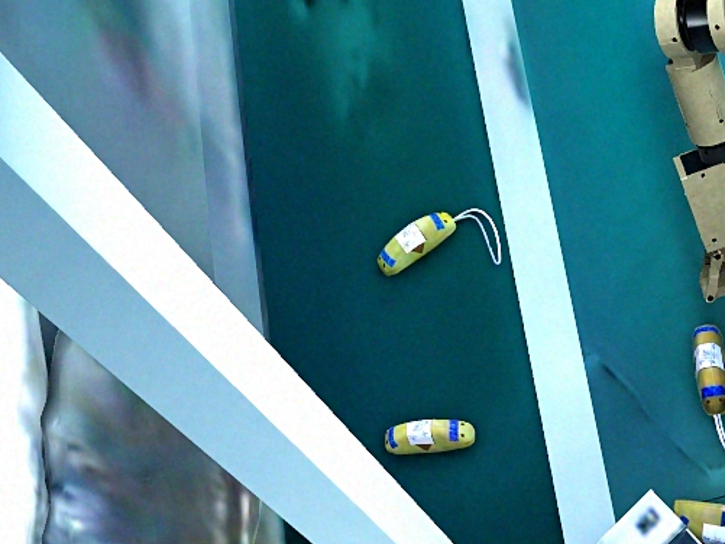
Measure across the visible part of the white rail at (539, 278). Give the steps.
Physical span ~ 5.1 cm
Endpoints: (516, 283), (565, 274)
Span in the image = sqrt((565 - 516)**2 + (283 - 274)**2) = 50 px
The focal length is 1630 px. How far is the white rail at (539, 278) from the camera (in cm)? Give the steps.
Distance = focal length * physical span / span in the image = 1630 * 5.1 / 50 = 166.3 cm
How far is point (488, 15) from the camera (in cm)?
181.5
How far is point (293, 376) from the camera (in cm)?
76.3
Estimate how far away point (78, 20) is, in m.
2.01
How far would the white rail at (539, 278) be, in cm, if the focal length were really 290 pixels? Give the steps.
Distance = focal length * physical span / span in the image = 290 * 5.1 / 50 = 29.6 cm
